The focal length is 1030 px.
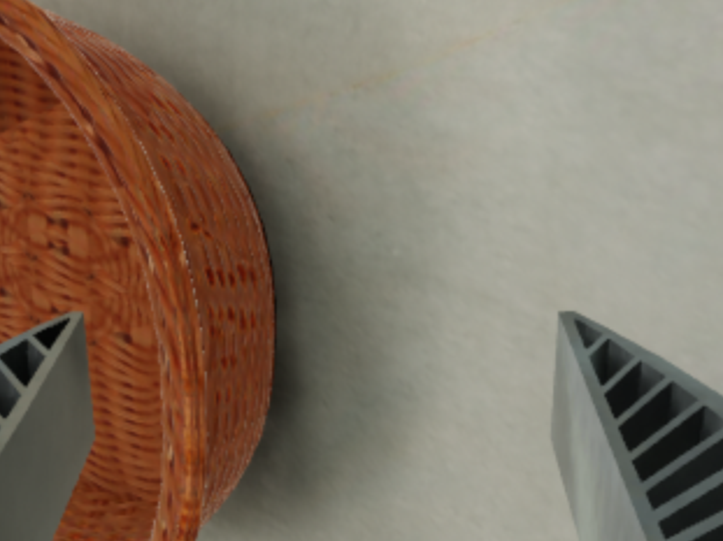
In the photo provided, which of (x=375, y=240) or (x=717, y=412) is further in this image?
(x=375, y=240)

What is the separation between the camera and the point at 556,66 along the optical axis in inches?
10.42

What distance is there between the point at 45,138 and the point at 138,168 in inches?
5.31

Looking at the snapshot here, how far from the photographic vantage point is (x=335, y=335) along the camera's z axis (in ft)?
1.09

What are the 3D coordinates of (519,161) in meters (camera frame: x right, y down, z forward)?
(0.043, -0.030, 0.277)

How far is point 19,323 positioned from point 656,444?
33.8 cm

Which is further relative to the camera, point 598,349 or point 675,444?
point 598,349

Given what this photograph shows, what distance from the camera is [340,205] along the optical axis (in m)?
0.32

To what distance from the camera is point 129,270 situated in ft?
1.24

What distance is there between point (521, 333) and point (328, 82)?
0.310ft

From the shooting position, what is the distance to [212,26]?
0.33m

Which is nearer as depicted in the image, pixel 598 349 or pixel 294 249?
pixel 598 349

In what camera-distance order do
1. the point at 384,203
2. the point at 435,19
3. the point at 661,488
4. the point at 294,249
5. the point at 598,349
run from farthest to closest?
the point at 294,249 → the point at 384,203 → the point at 435,19 → the point at 598,349 → the point at 661,488

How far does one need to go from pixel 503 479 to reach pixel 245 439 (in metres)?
0.08

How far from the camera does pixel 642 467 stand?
5.50 inches

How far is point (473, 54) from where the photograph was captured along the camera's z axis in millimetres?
278

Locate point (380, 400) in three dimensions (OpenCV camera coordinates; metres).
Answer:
(0.006, 0.041, 0.327)

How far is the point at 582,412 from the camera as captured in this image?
160 mm

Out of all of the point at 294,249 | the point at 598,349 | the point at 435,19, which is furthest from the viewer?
the point at 294,249

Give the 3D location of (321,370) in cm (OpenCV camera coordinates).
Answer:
(-1.3, 3.3, 33.9)

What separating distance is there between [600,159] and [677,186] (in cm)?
2.1

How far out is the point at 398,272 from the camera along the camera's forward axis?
31.1 cm
